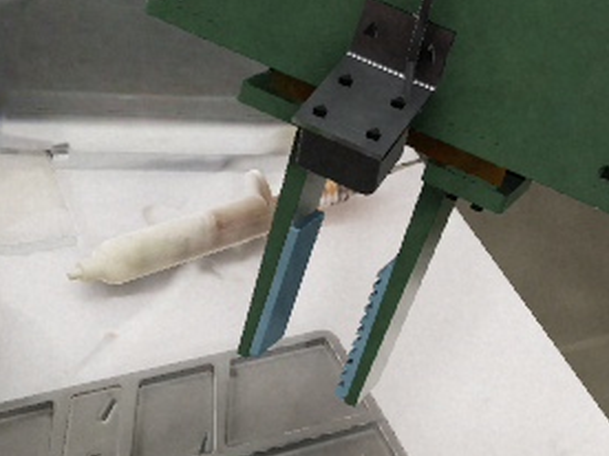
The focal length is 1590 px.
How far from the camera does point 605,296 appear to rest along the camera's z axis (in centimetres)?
175.3

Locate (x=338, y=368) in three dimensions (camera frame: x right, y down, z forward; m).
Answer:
(0.013, 0.054, 0.612)

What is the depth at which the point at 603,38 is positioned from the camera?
42.6 cm

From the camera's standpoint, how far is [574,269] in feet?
5.832

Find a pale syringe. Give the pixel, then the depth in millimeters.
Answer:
(146, 258), 625 millimeters

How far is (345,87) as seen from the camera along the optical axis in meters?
0.440

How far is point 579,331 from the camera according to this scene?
1.705 m

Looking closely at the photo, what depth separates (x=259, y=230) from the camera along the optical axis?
65.2 cm

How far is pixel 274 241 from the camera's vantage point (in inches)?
19.18

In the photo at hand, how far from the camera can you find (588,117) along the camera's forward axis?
17.04 inches
